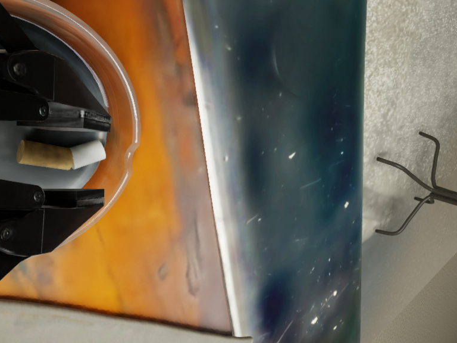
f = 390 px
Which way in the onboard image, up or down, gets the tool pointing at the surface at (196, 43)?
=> up
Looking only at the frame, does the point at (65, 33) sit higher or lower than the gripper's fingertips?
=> higher
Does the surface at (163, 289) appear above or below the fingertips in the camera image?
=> below
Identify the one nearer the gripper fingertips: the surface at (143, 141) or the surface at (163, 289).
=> the surface at (143, 141)
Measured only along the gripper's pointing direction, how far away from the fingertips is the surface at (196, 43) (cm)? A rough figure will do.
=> 33 centimetres
